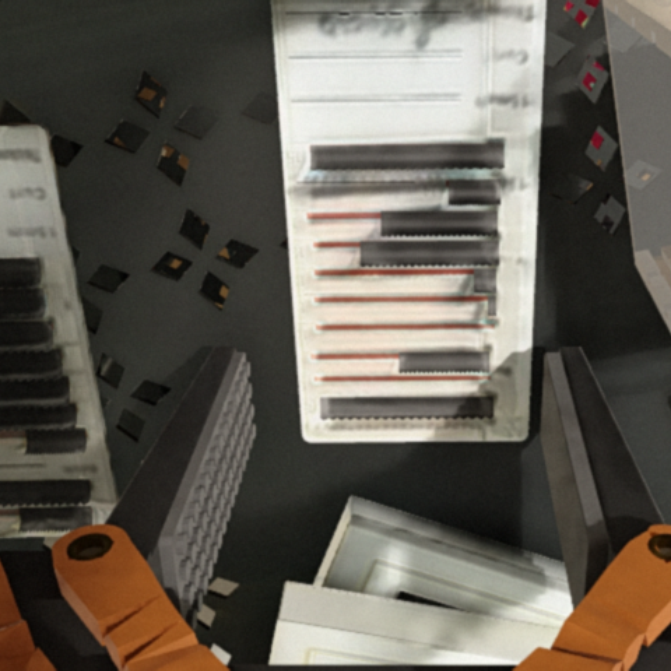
How far is the lash card located at (364, 195) from the end effector fingertips? A rough figure will do.
4 centimetres

Q: in the tool frame, how should the end effector translate to align with pixel (238, 506)? A rough figure will do.
Left by 4 centimetres / down by 4 centimetres

Give me the in-plane correction for aiming the gripper at pixel (297, 136). A rough figure will do.
Left by 2 centimetres / up by 5 centimetres

Does pixel (288, 101) lie closer than 10 centimetres to the tips of the claw? Return a boolean.
True

